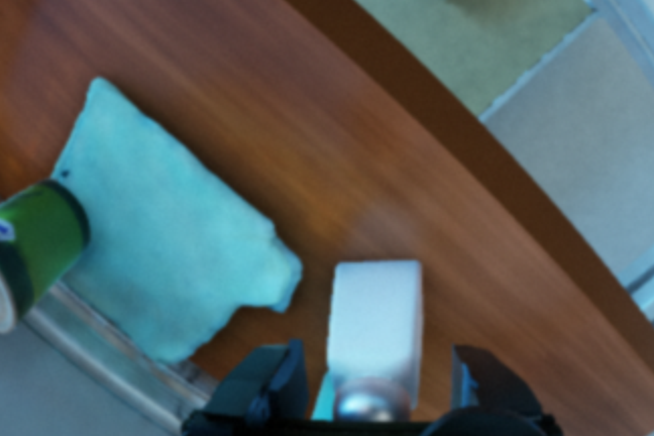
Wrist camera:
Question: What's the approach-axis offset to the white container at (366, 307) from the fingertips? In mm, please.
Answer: 14 mm.

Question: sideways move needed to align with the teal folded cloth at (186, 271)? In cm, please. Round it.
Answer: Left 9 cm.

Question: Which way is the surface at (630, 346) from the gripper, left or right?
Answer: Right.

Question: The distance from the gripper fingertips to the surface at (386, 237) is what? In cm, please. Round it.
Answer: 6 cm.

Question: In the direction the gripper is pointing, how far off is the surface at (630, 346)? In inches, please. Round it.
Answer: 2 in.

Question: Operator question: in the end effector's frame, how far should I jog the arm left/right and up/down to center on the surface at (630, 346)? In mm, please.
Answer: Right 130 mm; down 19 mm.

